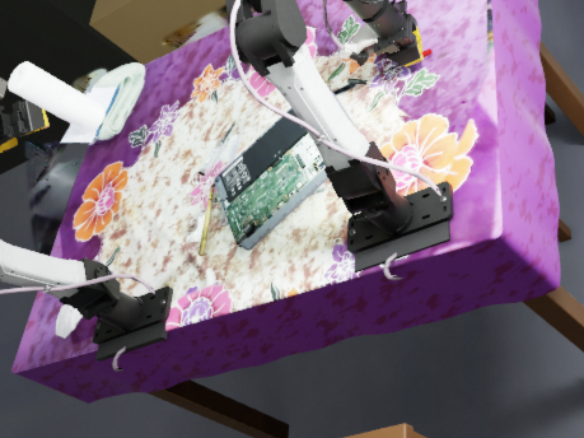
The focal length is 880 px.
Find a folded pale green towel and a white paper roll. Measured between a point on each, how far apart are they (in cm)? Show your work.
Folded pale green towel: at (116, 115), depth: about 212.8 cm
White paper roll: at (87, 115), depth: about 208.8 cm
Offset in the image plane: about 5.6 cm
Depth offset = 212.8 - 208.8 = 4.0 cm
Distance = sqrt(offset in the image plane^2 + depth offset^2) = sqrt(5.6^2 + 4.0^2) = 6.9 cm
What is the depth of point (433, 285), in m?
1.45
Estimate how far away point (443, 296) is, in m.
1.48
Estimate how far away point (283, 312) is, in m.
1.56
